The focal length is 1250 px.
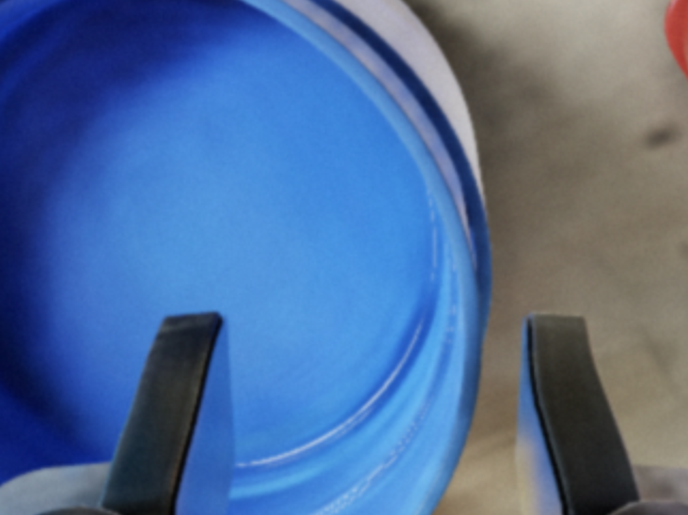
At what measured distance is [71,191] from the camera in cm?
22.0

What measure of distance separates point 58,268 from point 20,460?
3.4 cm

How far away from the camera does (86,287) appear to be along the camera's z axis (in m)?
0.225

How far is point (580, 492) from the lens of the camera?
0.109 meters

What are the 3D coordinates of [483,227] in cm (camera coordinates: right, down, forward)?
(2.2, -0.5, 19.3)

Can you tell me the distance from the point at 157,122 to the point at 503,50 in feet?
0.218

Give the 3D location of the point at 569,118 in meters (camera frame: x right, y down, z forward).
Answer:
(0.043, -0.027, 0.236)

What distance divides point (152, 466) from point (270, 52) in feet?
0.355

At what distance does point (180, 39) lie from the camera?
0.209 m

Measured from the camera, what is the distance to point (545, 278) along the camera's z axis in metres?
0.250

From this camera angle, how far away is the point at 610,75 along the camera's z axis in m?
0.231

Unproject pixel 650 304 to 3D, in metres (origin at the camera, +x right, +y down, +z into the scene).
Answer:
(0.062, 0.009, 0.249)

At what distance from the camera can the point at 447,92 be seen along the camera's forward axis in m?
0.204

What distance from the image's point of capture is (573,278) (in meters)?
0.249

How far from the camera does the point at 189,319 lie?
5.41 inches
